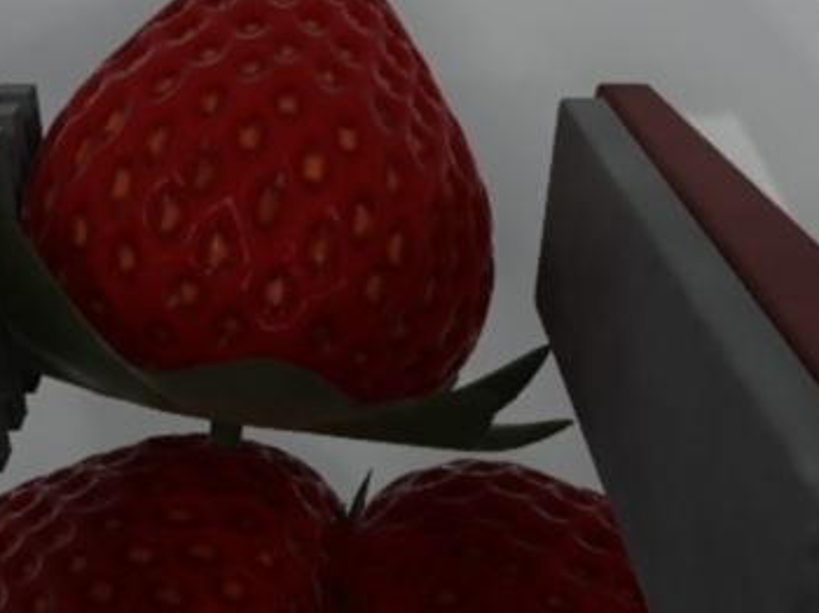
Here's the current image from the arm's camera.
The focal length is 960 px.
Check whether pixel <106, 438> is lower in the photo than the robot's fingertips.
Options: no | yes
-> yes
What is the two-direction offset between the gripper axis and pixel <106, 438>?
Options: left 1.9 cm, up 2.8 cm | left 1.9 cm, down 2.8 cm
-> left 1.9 cm, down 2.8 cm
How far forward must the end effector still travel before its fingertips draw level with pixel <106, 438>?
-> 0.5 cm
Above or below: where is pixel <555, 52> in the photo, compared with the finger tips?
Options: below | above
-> above
